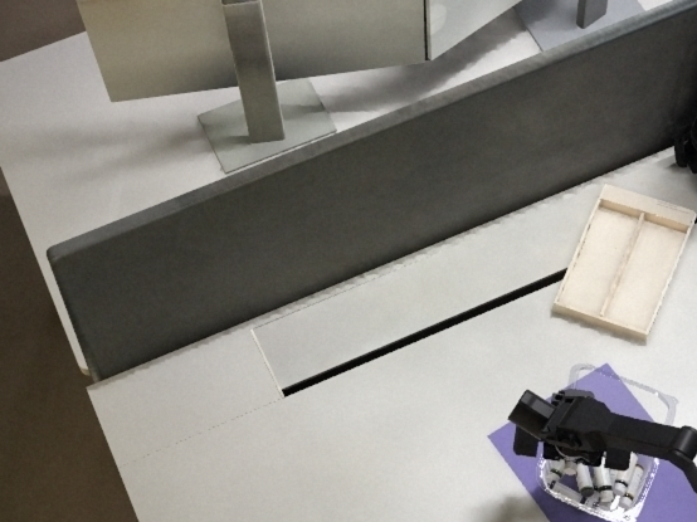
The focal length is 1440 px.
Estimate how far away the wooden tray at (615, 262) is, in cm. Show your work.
Actual span ~ 18.1 cm
Edges: (578, 243), (670, 279)
Span in the image = sqrt((670 - 578)**2 + (279 - 243)**2) = 99 px
Depth = focal length * actual span / span in the image = 1440 * 18.1 / 99 = 263.3 cm
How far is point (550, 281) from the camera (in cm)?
279.3
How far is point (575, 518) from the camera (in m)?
2.423
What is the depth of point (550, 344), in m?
2.598
